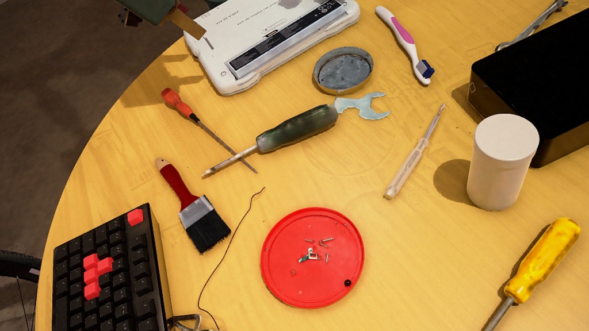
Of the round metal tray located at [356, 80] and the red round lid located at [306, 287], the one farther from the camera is the round metal tray.
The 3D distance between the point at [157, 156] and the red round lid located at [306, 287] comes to 31.4 centimetres.
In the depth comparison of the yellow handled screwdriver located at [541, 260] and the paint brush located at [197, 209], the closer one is the yellow handled screwdriver.
